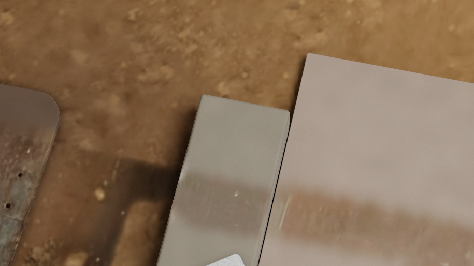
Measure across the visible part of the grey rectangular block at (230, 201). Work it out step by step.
Physical size ≈ 11.8 cm
Edges: (176, 189), (269, 211)
Apparent size = √((269 - 176)² + (211 - 189)²) = 96 px
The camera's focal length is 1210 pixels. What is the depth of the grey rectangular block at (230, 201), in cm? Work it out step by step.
Distance = focal length × physical size / apparent size = 1210 × 11.8 / 96 = 148.7 cm
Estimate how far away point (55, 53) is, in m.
1.636
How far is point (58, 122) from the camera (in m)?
1.585
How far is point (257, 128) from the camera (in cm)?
152.2
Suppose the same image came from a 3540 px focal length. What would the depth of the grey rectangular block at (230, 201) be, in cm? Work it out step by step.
Distance = focal length × physical size / apparent size = 3540 × 11.8 / 96 = 435.1 cm
